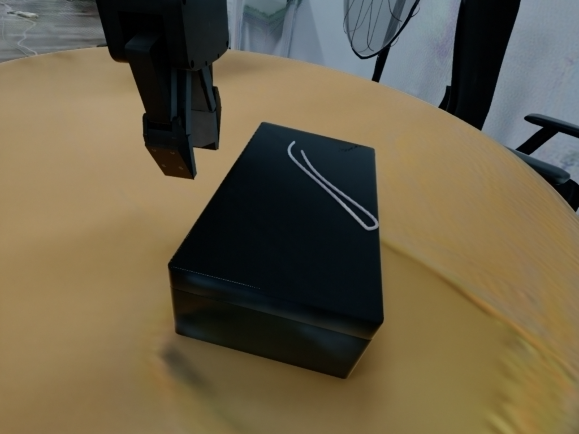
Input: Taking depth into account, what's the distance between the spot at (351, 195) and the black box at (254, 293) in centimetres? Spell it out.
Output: Fourteen centimetres
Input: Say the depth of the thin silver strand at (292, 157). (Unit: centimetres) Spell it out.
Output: Thirty-three centimetres
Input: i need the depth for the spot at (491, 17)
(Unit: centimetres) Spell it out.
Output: One hundred thirteen centimetres
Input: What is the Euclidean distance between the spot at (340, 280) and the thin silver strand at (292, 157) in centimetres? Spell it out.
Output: Sixteen centimetres
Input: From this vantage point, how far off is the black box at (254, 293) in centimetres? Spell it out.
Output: Twenty centimetres
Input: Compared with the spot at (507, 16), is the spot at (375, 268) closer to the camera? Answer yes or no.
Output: Yes
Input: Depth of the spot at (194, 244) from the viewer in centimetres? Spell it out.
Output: Twenty-two centimetres
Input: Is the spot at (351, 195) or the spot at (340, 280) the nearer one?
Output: The spot at (340, 280)
